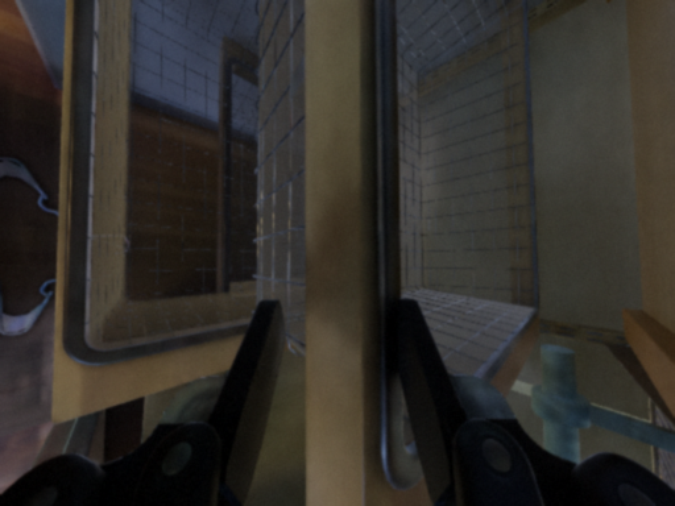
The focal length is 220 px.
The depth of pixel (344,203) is 81 mm.
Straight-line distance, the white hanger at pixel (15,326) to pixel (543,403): 1046 mm.
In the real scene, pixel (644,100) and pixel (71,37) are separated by 627 mm, point to point.
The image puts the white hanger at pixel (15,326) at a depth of 552 mm.
